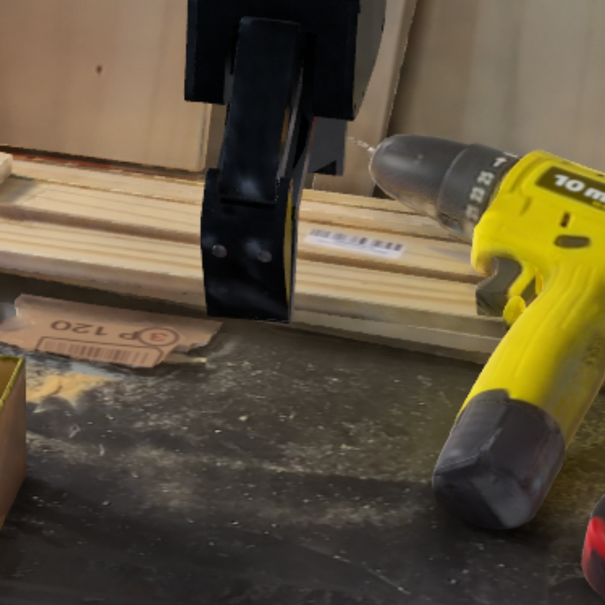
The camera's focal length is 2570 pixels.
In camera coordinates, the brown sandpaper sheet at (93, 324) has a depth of one hundred ten centimetres.
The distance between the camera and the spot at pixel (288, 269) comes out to eighty centimetres.
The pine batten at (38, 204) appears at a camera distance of one hundred thirteen centimetres.
